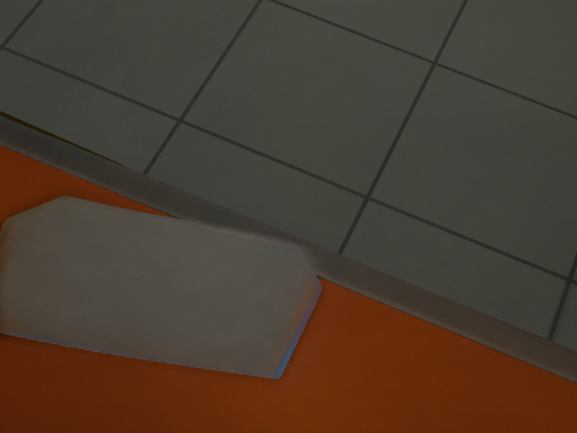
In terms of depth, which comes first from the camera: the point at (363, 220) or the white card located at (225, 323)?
the white card located at (225, 323)
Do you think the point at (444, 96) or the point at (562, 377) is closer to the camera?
the point at (562, 377)
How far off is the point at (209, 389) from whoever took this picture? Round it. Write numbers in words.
forty-eight centimetres
